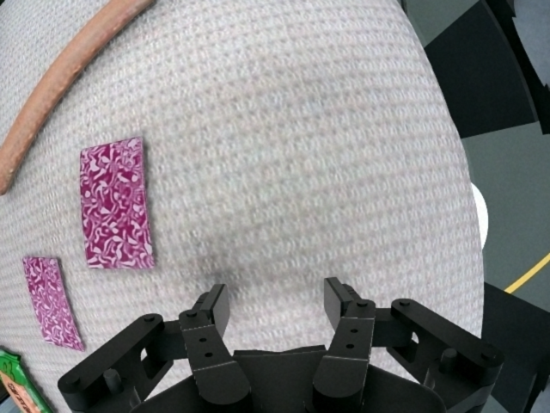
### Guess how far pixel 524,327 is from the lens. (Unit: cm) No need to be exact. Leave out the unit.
27

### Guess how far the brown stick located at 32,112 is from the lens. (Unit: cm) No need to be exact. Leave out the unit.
12

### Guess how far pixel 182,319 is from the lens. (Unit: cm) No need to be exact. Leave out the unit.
10

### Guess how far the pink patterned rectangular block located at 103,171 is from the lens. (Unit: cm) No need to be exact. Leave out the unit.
15

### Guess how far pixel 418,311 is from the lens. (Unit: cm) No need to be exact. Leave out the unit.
9

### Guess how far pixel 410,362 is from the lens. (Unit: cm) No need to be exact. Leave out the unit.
8

